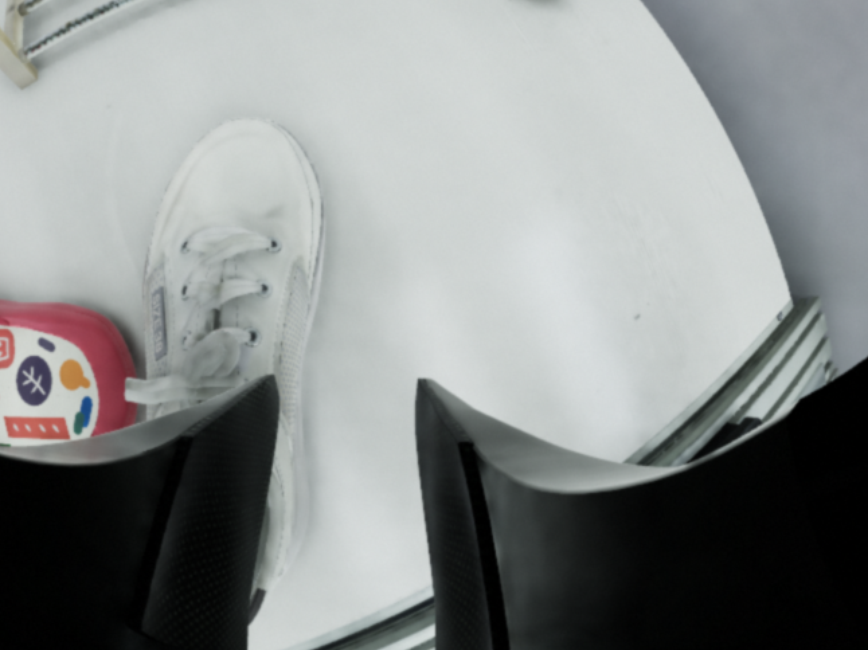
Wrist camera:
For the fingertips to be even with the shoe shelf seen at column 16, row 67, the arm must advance 7.4 inches.
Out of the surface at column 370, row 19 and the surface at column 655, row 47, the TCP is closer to the surface at column 370, row 19.
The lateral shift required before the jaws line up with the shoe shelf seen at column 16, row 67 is 9.3 inches to the left.
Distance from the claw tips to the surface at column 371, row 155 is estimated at 6.6 inches.
